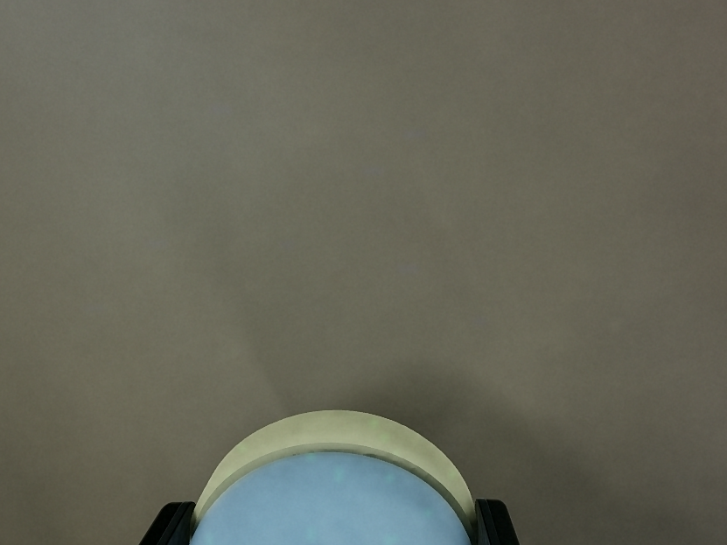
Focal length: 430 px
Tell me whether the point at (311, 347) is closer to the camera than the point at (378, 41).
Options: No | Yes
No
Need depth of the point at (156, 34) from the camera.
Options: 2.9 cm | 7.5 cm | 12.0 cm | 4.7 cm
12.0 cm
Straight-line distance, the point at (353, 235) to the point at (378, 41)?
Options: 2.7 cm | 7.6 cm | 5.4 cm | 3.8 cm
5.4 cm
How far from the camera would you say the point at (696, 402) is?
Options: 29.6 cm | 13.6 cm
13.6 cm
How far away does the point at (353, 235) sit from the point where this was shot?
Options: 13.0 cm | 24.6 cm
13.0 cm
